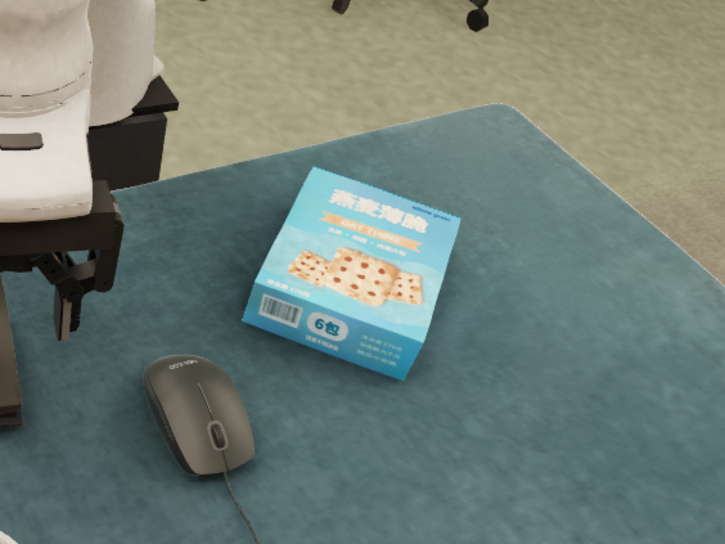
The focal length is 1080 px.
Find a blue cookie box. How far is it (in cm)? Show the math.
Location: (379, 283)
Opposite edges: (274, 242), (435, 300)
Apparent span = sqrt((435 - 274)^2 + (300 - 242)^2) = 171 px
True span ≈ 13.4 cm
Distance = focal length * true span / apparent span = 1080 * 13.4 / 171 = 84.6 cm
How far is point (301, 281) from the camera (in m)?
0.823
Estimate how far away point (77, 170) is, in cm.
51.9
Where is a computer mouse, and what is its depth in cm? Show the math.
Location: (194, 410)
Opposite edges: (158, 428), (240, 395)
Apparent span = sqrt((240 - 158)^2 + (428 - 395)^2) = 88 px
True span ≈ 6.2 cm
Distance = focal length * true span / apparent span = 1080 * 6.2 / 88 = 76.1 cm
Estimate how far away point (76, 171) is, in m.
0.518
